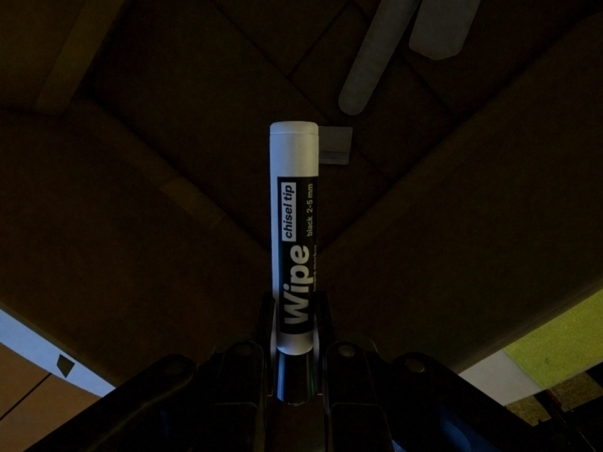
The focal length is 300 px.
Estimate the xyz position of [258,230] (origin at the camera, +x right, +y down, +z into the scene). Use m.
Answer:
(-0.058, 0.006, 0.400)

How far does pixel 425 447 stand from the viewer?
8.3 centimetres

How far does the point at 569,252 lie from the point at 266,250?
319 mm

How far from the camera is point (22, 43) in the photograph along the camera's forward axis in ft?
0.70

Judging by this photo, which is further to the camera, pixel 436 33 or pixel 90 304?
pixel 436 33

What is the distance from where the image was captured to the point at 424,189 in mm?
267

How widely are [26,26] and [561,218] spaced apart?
355 millimetres

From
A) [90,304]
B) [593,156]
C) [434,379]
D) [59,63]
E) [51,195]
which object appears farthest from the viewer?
[59,63]

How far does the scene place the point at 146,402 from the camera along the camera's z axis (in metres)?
0.07

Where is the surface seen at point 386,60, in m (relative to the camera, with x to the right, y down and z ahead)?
(0.084, -0.165, 0.300)

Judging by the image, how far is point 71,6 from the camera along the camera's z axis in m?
0.22

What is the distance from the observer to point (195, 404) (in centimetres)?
7.9

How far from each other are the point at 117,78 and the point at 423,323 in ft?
1.35

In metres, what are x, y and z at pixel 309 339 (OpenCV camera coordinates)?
(0.003, 0.047, 0.123)

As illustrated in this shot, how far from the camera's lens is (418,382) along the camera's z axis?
3.02 inches

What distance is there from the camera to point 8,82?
22.6cm

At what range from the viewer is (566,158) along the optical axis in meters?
0.17

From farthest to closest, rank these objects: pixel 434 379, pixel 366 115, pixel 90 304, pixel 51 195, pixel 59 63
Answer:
pixel 366 115, pixel 59 63, pixel 51 195, pixel 90 304, pixel 434 379

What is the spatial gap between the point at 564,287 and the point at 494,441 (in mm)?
93

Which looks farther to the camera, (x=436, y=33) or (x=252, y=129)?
(x=252, y=129)

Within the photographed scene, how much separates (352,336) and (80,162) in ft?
0.90

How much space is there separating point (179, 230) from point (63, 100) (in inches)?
6.17

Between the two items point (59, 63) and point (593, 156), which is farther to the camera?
point (59, 63)
